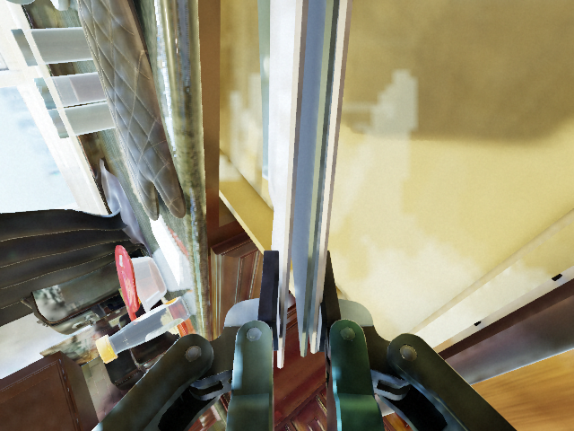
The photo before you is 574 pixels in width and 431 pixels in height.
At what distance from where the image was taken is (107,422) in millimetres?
78

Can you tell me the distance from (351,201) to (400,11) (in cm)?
18.6

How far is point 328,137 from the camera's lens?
7.6 centimetres

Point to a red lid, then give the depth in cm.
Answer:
[129,283], 81.0 cm

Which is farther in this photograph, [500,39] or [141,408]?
[500,39]

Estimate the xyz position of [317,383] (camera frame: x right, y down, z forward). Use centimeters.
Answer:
(13.5, 73.1, 128.1)

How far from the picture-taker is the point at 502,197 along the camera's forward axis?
0.22 m

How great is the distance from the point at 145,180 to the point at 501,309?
0.41 meters

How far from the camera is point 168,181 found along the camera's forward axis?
348 mm

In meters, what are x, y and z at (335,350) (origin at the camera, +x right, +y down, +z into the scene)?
(0.016, 0.043, 0.094)

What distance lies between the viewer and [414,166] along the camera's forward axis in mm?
266

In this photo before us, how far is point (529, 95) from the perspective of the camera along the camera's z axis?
0.18 meters

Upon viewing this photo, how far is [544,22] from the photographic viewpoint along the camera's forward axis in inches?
6.63

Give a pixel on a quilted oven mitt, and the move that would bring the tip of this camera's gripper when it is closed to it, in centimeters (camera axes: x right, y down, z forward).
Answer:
[152,159], offset (-16.5, -9.0, 20.8)

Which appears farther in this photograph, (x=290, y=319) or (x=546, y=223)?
(x=290, y=319)

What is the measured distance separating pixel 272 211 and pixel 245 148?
0.391 ft

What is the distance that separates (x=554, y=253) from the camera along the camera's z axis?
155 millimetres

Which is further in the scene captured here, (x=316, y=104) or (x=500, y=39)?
(x=500, y=39)

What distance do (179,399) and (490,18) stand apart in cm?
26.4

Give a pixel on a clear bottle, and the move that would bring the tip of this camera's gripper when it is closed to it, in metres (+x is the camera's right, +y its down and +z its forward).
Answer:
(169, 313), offset (-0.266, 0.194, 0.511)
